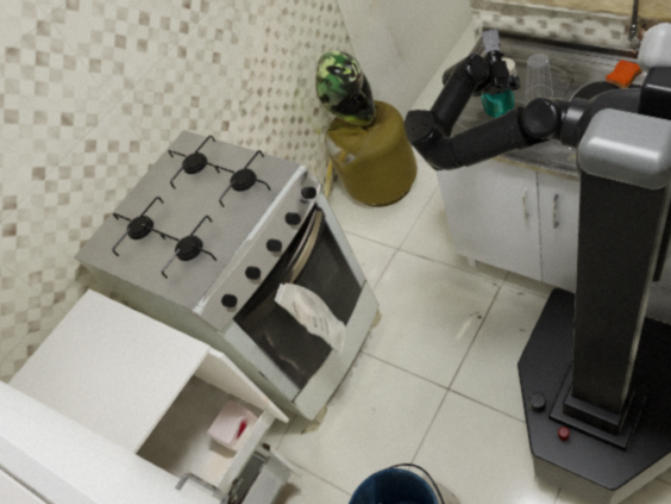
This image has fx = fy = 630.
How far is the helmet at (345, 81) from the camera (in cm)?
254.7
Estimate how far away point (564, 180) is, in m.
1.908
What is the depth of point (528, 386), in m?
2.079
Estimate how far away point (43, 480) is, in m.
0.394
